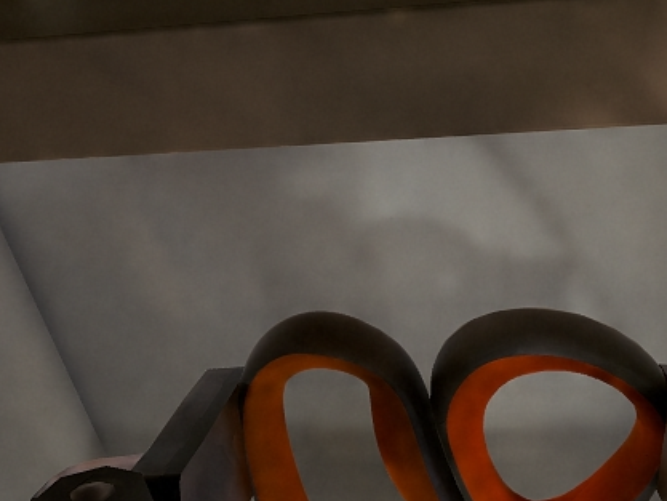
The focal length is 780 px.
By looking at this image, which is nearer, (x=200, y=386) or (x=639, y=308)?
(x=200, y=386)

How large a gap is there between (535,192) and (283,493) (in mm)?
118

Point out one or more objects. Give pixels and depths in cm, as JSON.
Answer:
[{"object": "orange handled scissors", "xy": [453, 479], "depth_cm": 13.3}]

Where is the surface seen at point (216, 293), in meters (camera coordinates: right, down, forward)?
(-0.037, 0.014, 0.259)

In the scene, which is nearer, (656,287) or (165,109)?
(165,109)

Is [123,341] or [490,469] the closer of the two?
[490,469]

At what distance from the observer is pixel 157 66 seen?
0.112 m

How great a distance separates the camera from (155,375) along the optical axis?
0.284 meters

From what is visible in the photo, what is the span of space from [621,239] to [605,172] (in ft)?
0.072

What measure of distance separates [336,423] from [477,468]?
0.507ft

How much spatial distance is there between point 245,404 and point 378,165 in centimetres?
11.3

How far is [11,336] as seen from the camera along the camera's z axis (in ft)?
0.871

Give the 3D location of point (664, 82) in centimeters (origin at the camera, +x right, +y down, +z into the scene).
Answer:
(4.2, -2.2, 9.7)

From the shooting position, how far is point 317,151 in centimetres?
22.4

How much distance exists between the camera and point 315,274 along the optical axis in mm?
246

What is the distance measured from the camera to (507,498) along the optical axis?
0.440 ft

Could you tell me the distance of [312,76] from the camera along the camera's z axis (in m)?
0.107

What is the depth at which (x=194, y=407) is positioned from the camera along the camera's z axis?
0.390 ft
